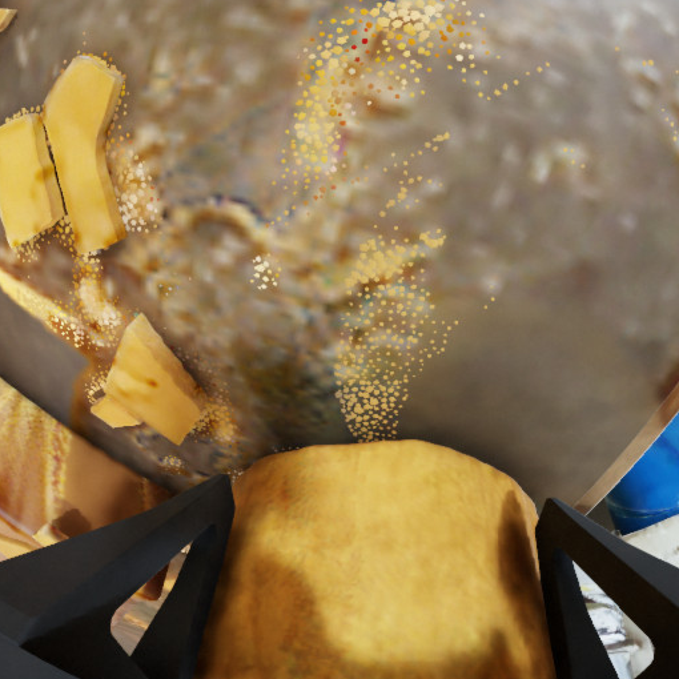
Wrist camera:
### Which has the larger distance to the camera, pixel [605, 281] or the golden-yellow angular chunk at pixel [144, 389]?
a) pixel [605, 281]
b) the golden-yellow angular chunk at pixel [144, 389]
b) the golden-yellow angular chunk at pixel [144, 389]

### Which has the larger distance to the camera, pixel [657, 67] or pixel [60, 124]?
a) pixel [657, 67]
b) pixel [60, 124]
b) pixel [60, 124]

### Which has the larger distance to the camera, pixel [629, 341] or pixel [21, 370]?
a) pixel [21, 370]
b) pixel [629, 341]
a) pixel [21, 370]

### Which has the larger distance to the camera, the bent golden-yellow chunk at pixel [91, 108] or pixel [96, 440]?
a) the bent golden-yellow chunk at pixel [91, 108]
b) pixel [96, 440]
b) pixel [96, 440]

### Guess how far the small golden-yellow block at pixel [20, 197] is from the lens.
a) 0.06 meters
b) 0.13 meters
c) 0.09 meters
c) 0.09 meters

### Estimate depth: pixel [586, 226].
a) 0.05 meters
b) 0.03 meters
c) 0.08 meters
c) 0.08 meters

